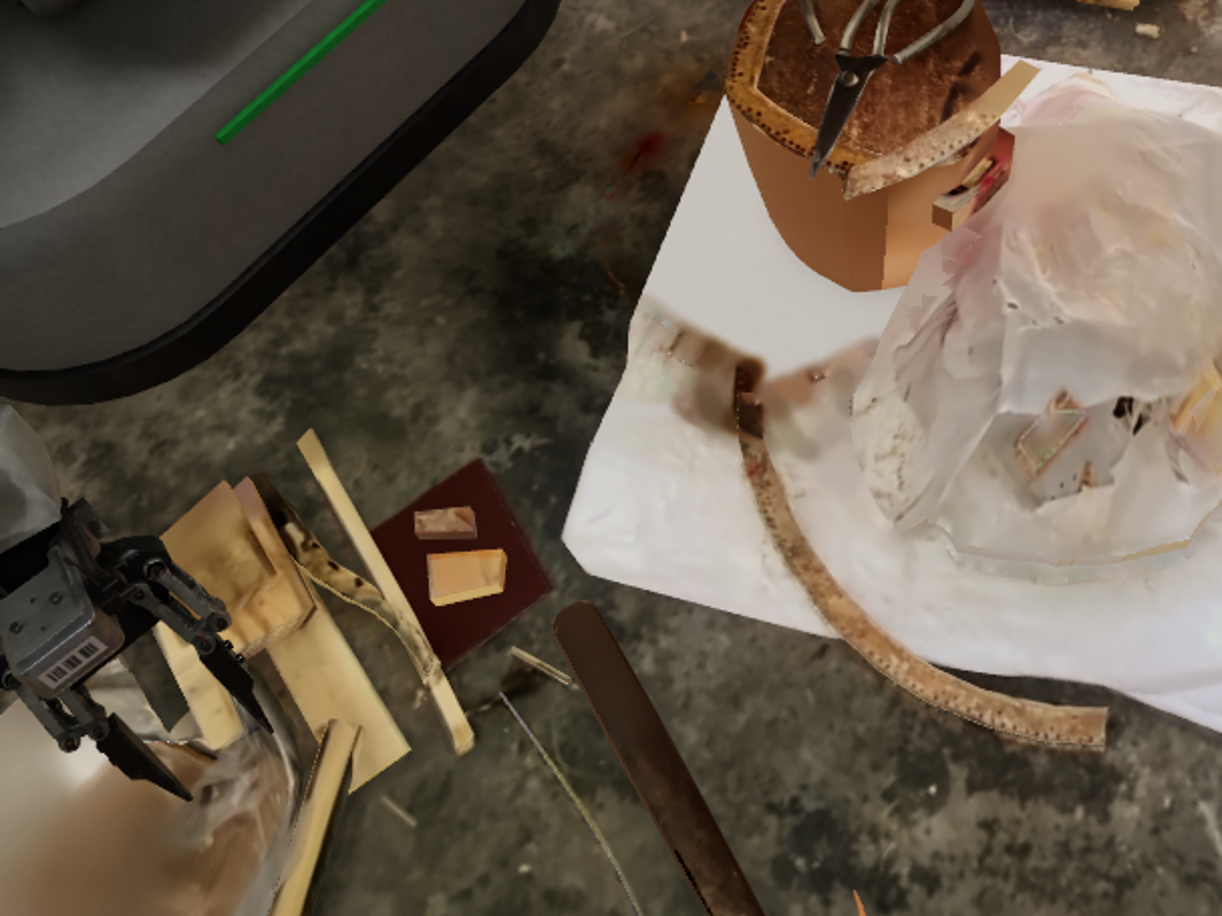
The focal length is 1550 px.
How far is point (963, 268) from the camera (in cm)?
107.1
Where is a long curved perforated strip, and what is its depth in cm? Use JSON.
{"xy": [929, 685], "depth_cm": 101.1}
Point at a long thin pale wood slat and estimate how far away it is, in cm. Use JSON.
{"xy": [309, 441], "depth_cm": 112.5}
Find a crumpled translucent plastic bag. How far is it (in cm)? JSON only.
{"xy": [1112, 232], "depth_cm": 104.8}
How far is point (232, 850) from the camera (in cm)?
95.1
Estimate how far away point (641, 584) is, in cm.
106.0
